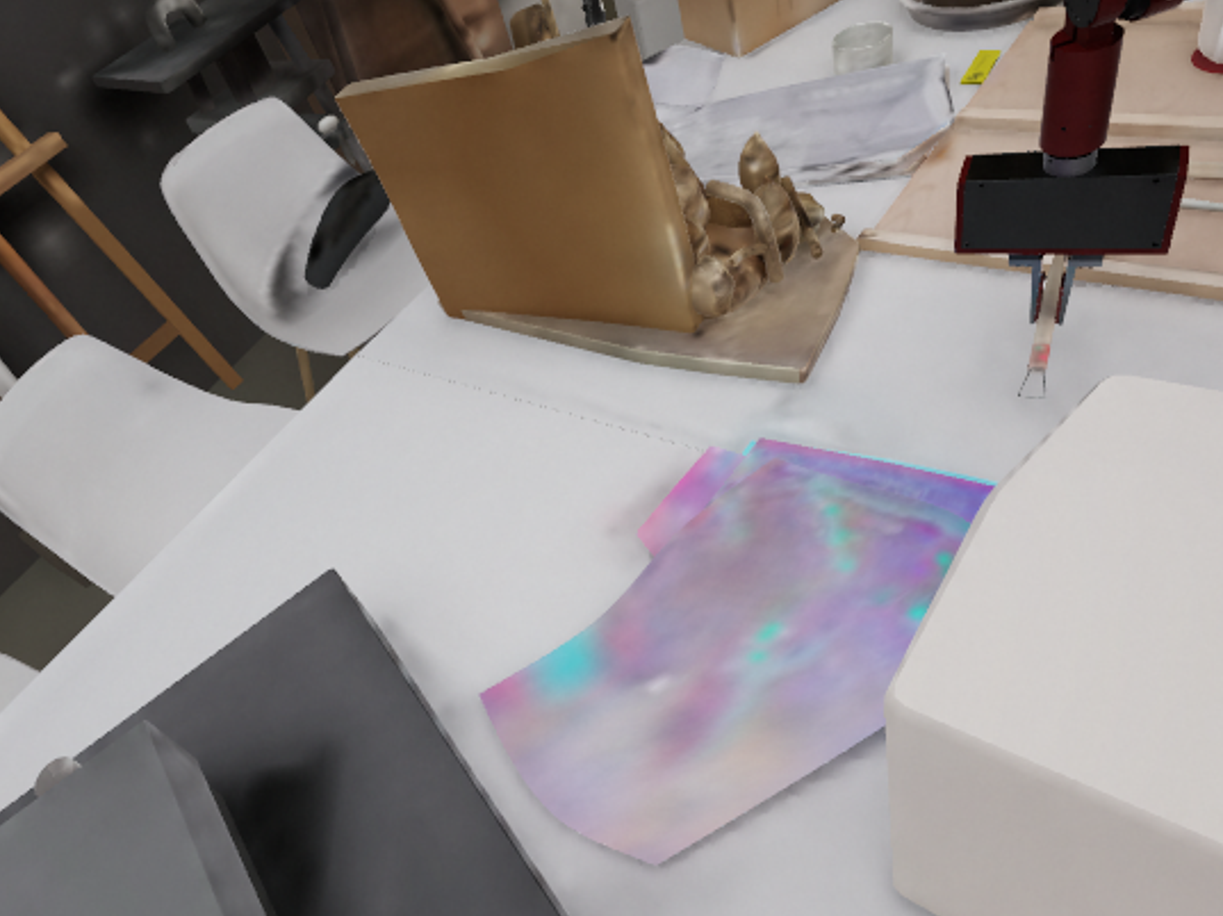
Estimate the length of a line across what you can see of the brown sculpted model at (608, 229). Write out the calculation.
Actual size ≈ 49.2 cm
Opposite edges: (431, 68), (773, 380)
Size in the image = √((773 - 431)² + (380 - 68)²) = 463 px
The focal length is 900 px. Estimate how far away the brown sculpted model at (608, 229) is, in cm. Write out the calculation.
Depth = focal length · actual size / size in the image = 900 · 49.2 / 463 = 95.6 cm
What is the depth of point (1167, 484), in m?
0.469
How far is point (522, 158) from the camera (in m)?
0.970
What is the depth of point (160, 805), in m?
0.624
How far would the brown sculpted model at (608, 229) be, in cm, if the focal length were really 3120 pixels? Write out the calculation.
Depth = focal length · actual size / size in the image = 3120 · 49.2 / 463 = 331.5 cm
